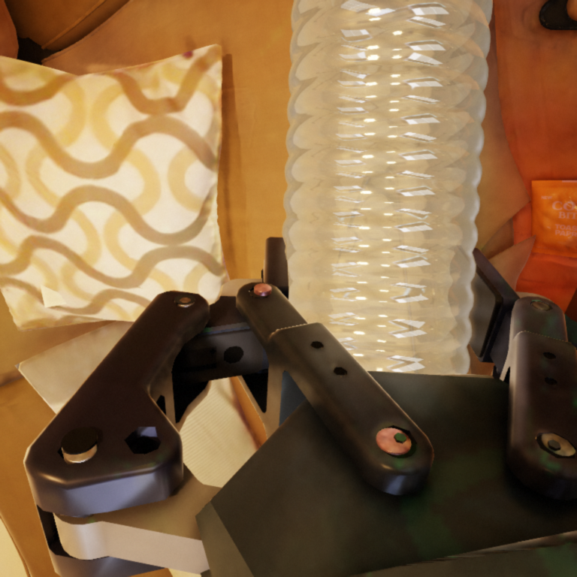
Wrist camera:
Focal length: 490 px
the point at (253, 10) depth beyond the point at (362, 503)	49.4 cm.
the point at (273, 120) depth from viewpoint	62.0 cm.
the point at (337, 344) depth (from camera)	9.8 cm.
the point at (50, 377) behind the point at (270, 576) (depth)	79.8 cm.
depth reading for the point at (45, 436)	7.7 cm.
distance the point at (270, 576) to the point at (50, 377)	90.8 cm.
